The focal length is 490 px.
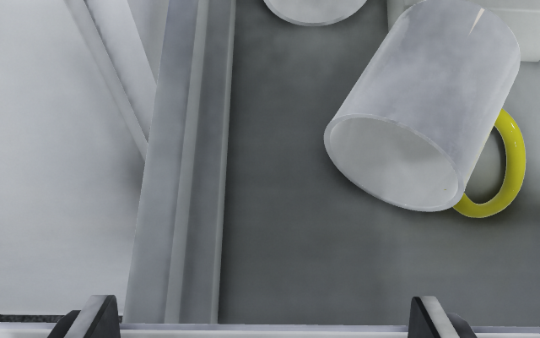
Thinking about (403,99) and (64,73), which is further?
(64,73)

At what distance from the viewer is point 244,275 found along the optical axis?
0.287m

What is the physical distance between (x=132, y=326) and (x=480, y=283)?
0.213m

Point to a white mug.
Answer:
(428, 99)

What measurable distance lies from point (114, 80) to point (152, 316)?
148mm

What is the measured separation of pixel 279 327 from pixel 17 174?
0.305 m

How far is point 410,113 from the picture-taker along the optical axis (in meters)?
0.241

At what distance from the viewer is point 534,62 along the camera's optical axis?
359 mm

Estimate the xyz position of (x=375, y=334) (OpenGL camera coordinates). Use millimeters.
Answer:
(32, -50, -149)

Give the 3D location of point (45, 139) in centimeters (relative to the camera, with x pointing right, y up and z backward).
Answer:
(-15.1, 2.0, -33.1)

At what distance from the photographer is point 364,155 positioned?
0.314 metres

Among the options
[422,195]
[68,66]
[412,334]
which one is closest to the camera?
[412,334]

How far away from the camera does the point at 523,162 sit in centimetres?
30.5

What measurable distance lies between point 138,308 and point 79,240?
0.330 meters

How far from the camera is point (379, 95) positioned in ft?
0.827

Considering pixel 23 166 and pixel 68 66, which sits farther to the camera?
pixel 23 166

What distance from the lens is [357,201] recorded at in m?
0.308

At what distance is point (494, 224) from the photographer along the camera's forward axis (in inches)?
11.83
